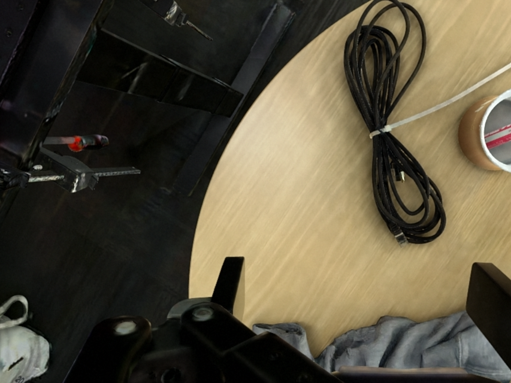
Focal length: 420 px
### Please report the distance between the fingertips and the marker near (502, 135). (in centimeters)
The gap is 38.0 centimetres.

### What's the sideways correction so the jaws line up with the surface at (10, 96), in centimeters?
Roughly 28.5 centimetres left.

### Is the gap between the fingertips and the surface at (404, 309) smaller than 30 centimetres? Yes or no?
No

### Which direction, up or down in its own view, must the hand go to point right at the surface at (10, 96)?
Up, in the camera frame.

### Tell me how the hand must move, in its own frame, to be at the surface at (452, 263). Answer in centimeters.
Go 19.2 centimetres right, 16.5 centimetres down and 33.7 centimetres forward.

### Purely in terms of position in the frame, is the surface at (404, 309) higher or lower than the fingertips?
The surface at (404, 309) is lower in the frame.

